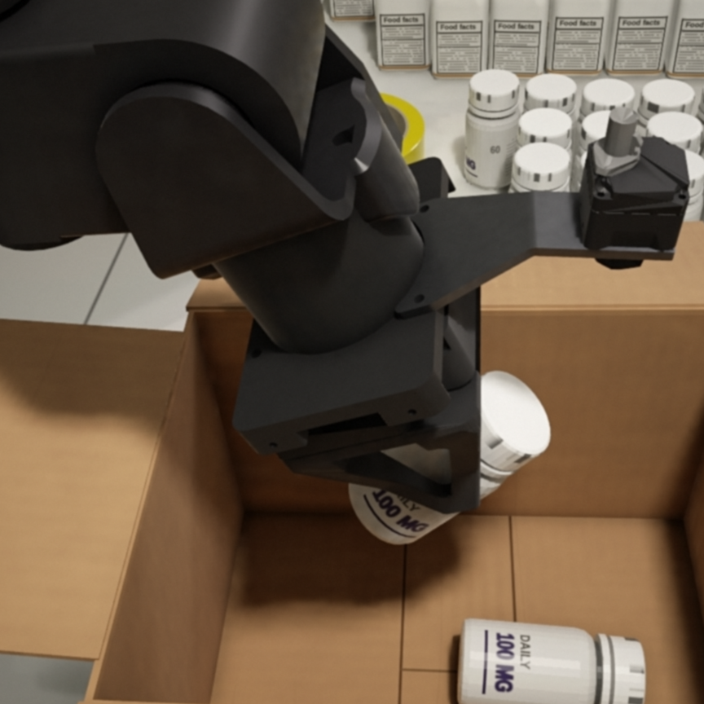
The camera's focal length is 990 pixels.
the white jar at [521, 666] depth value: 42.3 cm
point [235, 275] to the white jar at [521, 666] straight line: 23.7 cm
point [283, 64] z distance from camera: 23.7 cm
closest between the yellow capped jar at [470, 39] and point [529, 619]: point [529, 619]
depth reading for point [484, 610]: 48.5 cm
dist the yellow capped jar at [470, 39] to point [529, 619]: 51.1 cm
point [563, 14] depth (from camera): 79.6 cm
